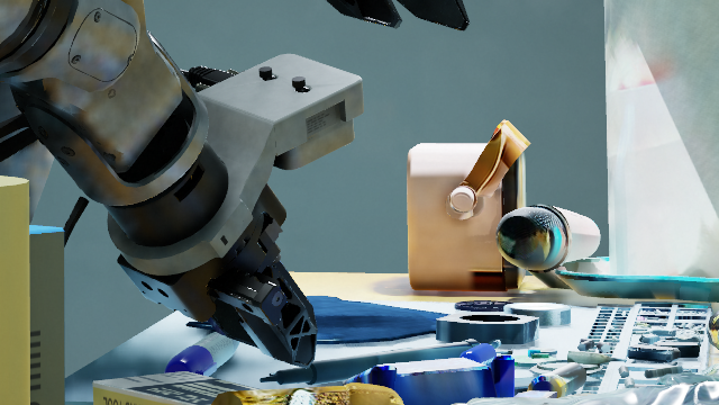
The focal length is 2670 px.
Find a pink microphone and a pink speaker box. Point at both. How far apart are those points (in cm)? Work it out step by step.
Pink microphone: pixel (546, 246), depth ≈ 148.7 cm
Pink speaker box: pixel (458, 242), depth ≈ 154.6 cm
Gap in the image plane ≈ 4.7 cm
Depth gap = 154.6 − 148.7 = 5.9 cm
Distance = √(gap in the image plane² + depth gap²) = √(4.7² + 5.9²) = 7.5 cm
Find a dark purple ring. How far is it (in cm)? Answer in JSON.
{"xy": [500, 305], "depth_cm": 147.2}
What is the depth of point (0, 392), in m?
0.707
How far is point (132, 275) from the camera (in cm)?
110.2
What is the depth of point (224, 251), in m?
1.075
